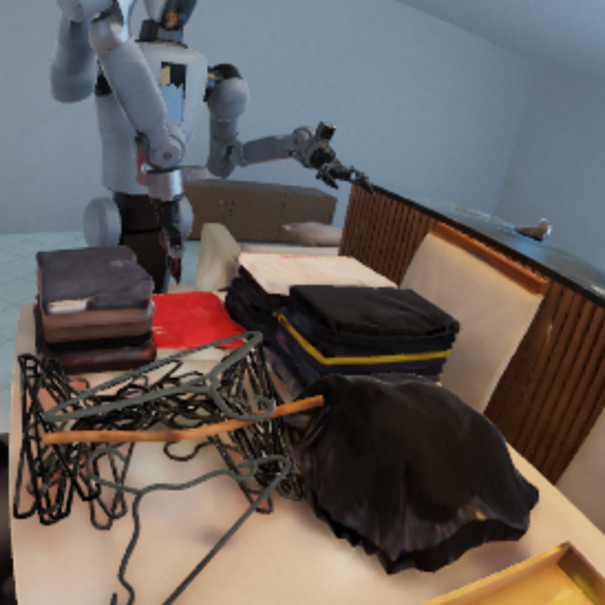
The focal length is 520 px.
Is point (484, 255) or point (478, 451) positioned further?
point (484, 255)

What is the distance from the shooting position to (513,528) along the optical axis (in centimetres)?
57.6

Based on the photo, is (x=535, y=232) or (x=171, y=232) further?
(x=535, y=232)

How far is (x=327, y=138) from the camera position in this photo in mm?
1345

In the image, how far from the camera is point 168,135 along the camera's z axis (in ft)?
3.106

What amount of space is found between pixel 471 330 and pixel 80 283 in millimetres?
808

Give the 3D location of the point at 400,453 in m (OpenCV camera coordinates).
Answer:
(0.118, 0.180, 0.591)

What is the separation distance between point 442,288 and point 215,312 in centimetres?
54.6

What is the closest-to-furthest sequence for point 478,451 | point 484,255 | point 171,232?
point 478,451, point 171,232, point 484,255

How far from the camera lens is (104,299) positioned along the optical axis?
2.584 ft

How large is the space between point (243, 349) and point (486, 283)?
59.3 cm

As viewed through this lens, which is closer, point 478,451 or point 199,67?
point 478,451

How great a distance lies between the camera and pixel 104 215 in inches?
46.29

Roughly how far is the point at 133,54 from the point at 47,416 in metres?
0.612

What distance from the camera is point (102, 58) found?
0.794 m

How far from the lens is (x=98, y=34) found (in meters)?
0.756

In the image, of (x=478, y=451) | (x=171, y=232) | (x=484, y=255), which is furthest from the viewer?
(x=484, y=255)

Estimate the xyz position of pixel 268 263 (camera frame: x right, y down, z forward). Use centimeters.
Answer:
(-6.9, -7.9, 104.4)

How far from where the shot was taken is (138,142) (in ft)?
3.116

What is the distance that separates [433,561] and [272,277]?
1.969 feet

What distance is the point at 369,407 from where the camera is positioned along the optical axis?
627 mm

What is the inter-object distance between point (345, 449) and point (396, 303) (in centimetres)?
37.3

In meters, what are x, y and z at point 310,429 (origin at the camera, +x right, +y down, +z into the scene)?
(0.010, 0.171, 0.680)
